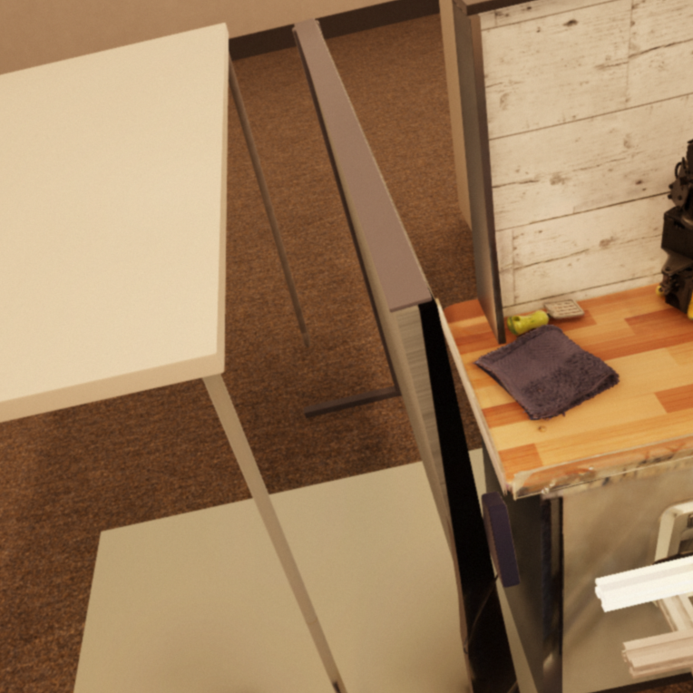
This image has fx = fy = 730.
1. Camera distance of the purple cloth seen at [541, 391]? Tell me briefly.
I'd estimate 0.76 m.
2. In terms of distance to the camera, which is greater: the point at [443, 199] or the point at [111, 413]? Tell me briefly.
The point at [443, 199] is further away.
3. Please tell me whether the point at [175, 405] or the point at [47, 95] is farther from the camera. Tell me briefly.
The point at [175, 405].
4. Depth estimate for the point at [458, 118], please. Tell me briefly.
Depth: 1.75 m.
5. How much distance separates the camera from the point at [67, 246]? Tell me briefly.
I'd say 0.75 m.
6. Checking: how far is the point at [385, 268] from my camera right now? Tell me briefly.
Depth: 0.55 m.
